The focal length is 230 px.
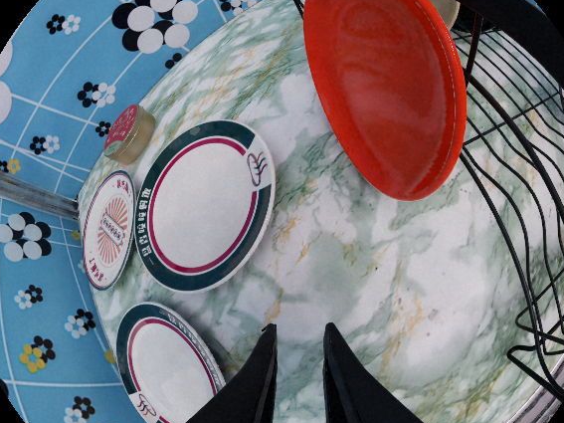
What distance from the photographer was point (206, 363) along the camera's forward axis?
16.5cm

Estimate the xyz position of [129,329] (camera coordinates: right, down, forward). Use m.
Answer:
(-0.184, 0.140, 0.205)

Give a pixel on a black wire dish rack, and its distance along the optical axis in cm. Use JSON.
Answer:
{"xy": [532, 155], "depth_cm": 4.3}

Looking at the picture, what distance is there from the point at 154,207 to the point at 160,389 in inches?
8.51

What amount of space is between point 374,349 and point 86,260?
41.5 cm

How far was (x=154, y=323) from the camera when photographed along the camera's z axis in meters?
0.20

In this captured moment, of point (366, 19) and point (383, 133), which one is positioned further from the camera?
point (383, 133)

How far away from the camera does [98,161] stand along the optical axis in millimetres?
369

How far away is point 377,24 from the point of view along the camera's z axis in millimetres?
85

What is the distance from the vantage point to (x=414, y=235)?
5.92 inches

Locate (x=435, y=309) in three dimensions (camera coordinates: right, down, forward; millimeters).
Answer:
(112, 70, 130)

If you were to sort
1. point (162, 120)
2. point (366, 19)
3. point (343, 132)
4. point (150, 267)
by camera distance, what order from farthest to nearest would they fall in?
point (162, 120)
point (150, 267)
point (343, 132)
point (366, 19)

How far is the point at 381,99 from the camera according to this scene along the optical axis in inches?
4.80

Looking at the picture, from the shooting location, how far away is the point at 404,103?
0.10m

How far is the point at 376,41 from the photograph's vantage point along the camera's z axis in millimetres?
95

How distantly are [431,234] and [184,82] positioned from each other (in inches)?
15.74

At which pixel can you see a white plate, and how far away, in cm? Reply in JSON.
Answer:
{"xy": [228, 206], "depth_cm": 20.4}

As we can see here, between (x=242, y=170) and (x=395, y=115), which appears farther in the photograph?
(x=242, y=170)

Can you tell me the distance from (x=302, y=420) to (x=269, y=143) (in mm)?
257
